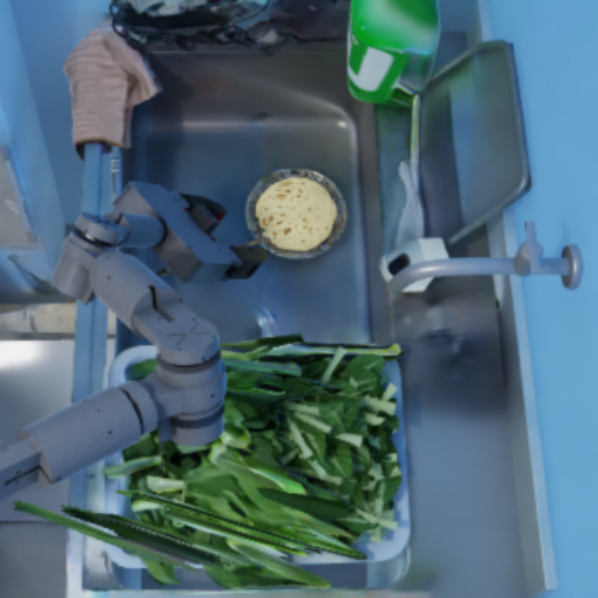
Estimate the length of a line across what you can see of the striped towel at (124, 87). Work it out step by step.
Real span ≈ 15.0 cm
Edge pixels: (69, 95), (159, 83)
Span in the image = √((159 - 69)² + (95 - 83)²) = 91 px
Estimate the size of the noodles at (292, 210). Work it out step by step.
Real span ≈ 13.5 cm
Edge pixels: (269, 187), (322, 240)
Span in the image = √((322 - 269)² + (240 - 187)²) = 75 px
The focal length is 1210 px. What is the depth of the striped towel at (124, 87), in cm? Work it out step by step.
Distance = focal length · real span / span in the image = 1210 · 15.0 / 91 = 199.5 cm
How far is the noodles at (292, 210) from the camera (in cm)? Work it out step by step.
Distance = focal length · real span / span in the image = 1210 · 13.5 / 75 = 217.8 cm
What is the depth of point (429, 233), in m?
1.943
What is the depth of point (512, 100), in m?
1.839
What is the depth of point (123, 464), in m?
1.776
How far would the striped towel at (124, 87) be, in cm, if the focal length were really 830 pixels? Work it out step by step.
Distance = focal length · real span / span in the image = 830 · 15.0 / 91 = 136.8 cm
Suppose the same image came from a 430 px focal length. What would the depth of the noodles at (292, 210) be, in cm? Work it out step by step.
Distance = focal length · real span / span in the image = 430 · 13.5 / 75 = 77.4 cm
